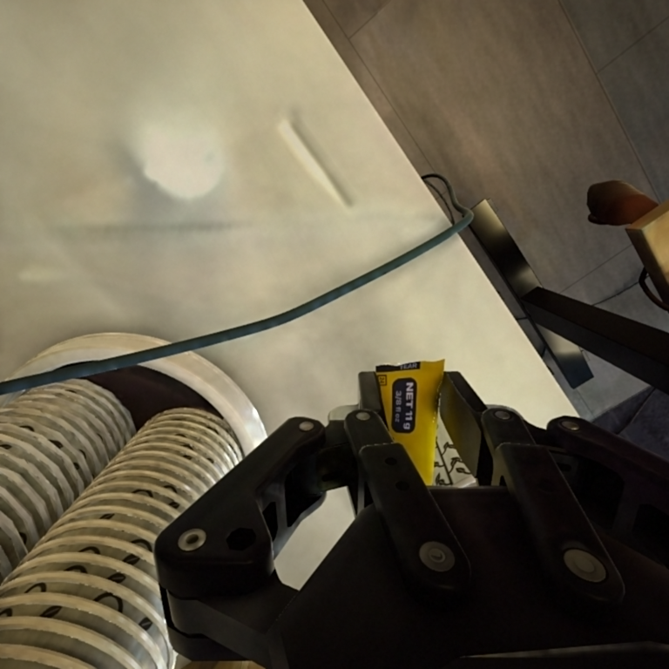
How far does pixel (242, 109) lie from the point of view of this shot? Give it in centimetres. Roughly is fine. It's 26 cm away.
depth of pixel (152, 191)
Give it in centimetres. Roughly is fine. 28 cm from the camera.
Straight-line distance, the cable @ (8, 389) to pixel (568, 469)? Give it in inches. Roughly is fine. Close to 9 in.
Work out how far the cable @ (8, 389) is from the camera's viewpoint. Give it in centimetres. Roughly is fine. Maybe 18 cm.
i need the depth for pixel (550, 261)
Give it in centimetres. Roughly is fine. 114 cm.
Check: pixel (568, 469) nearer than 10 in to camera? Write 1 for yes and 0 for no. 1
